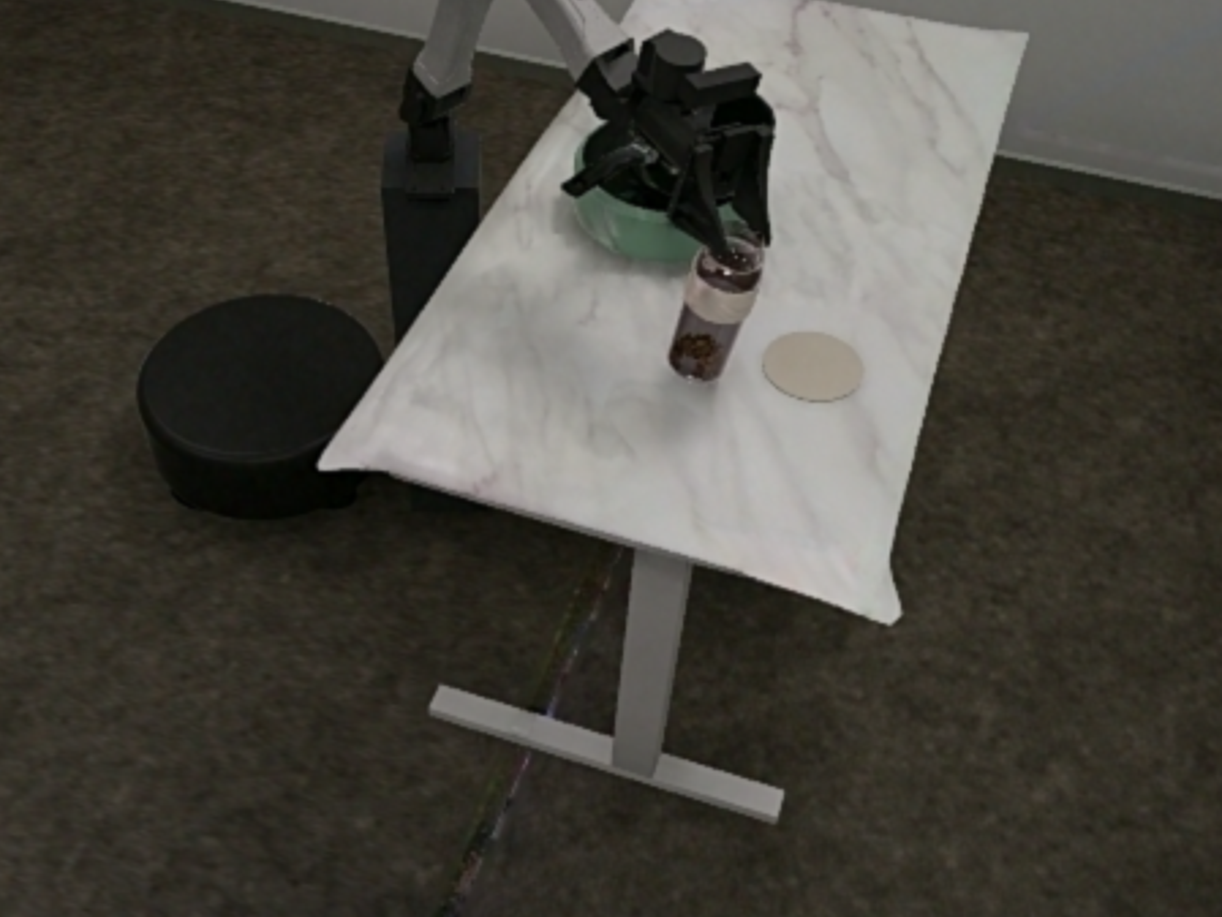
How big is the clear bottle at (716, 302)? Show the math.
True size: about 20.3 cm
Edge pixels: (690, 383), (744, 220)
Apparent size = sqrt((744 - 690)^2 + (383 - 220)^2) = 172 px
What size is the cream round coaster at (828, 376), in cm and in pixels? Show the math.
True size: about 12.6 cm
Edge pixels: (762, 367), (862, 367)
Apparent size = 862 - 762 = 100 px
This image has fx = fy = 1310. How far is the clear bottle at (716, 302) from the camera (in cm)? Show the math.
Distance = focal length * true size / apparent size = 1310 * 20.3 / 172 = 154.6 cm
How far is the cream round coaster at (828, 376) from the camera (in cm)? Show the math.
Distance = focal length * true size / apparent size = 1310 * 12.6 / 100 = 165.1 cm
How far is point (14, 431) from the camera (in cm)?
255.0
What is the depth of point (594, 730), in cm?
213.6
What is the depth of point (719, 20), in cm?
215.6
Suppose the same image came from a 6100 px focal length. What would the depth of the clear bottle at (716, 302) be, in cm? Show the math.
Distance = focal length * true size / apparent size = 6100 * 20.3 / 172 = 719.9 cm
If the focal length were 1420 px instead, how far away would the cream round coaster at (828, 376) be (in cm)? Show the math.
Distance = focal length * true size / apparent size = 1420 * 12.6 / 100 = 178.9 cm
